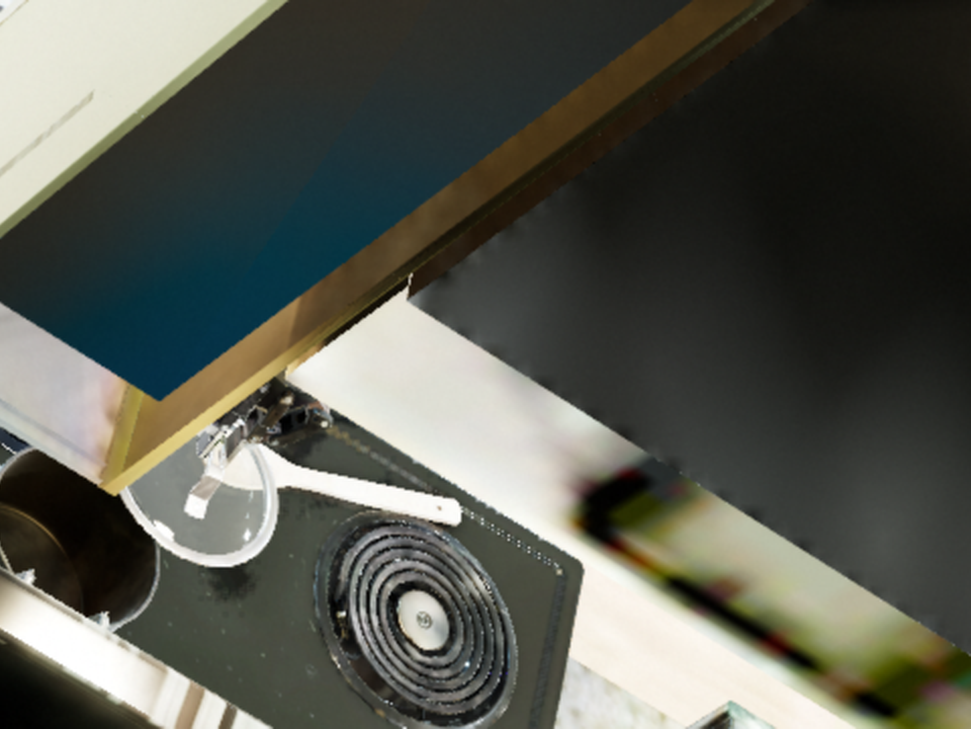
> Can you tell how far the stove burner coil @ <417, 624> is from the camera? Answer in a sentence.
The camera sees the stove burner coil @ <417, 624> at a depth of 4.83 m.
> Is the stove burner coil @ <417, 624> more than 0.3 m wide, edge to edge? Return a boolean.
False
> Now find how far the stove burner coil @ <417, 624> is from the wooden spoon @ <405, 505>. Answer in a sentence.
The estimated distance from the stove burner coil @ <417, 624> to the wooden spoon @ <405, 505> is 0.13 m.
